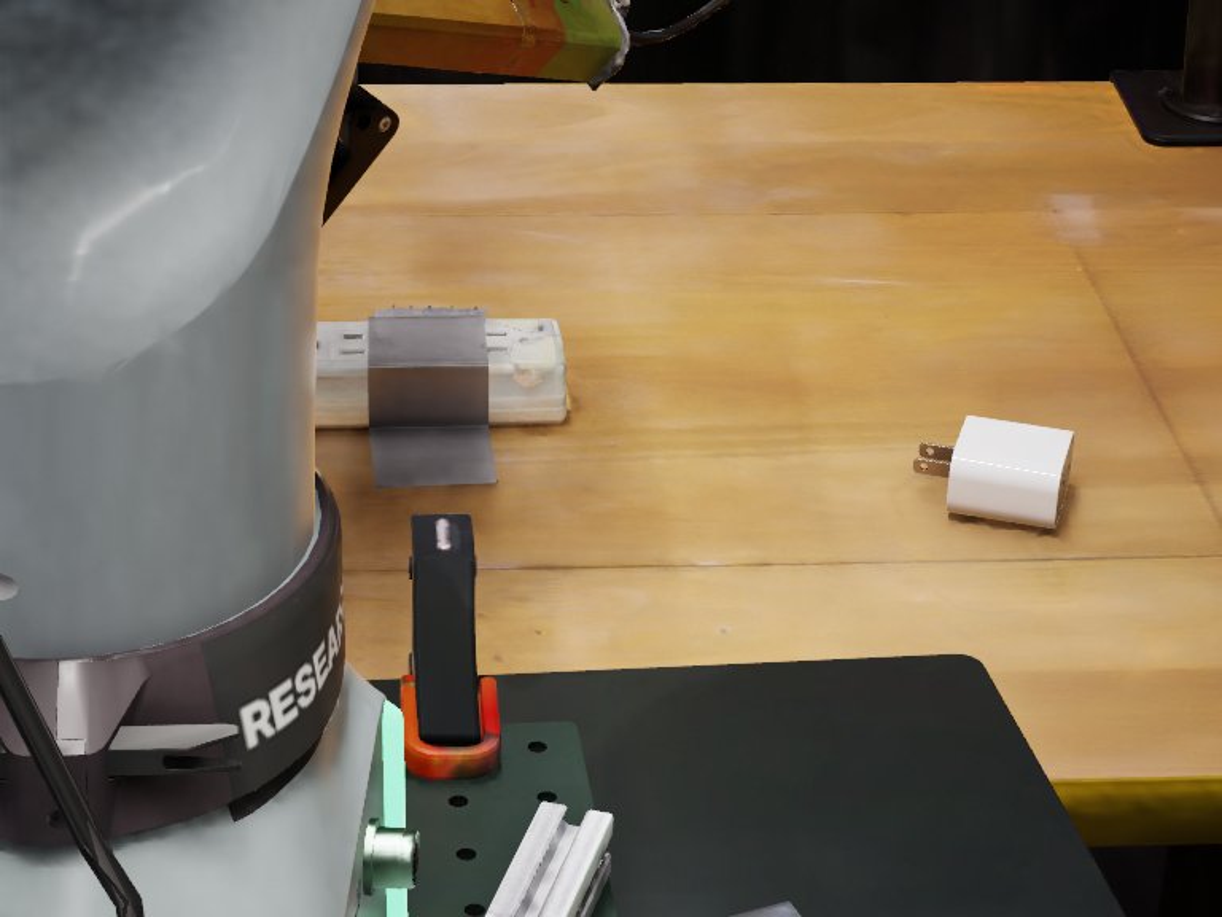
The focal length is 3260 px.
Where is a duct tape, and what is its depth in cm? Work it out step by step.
Pixel: (441, 363)
Edge pixels: (367, 398), (488, 391)
Span in the image = √((488 - 367)² + (398 - 391)²) = 121 px
Real span ≈ 4.8 cm
Depth = focal length × real span / span in the image = 3260 × 4.8 / 121 = 129.3 cm
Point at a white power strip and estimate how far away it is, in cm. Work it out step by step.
Pixel: (537, 390)
Edge pixels: (488, 372), (566, 368)
Span in the image = √((566 - 488)² + (372 - 368)²) = 78 px
Real span ≈ 3.1 cm
Depth = focal length × real span / span in the image = 3260 × 3.1 / 78 = 129.6 cm
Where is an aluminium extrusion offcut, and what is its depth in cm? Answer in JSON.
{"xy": [556, 854], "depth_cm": 88.3}
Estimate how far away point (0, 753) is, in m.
0.668
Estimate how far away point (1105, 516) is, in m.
1.250
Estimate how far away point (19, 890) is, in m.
0.679
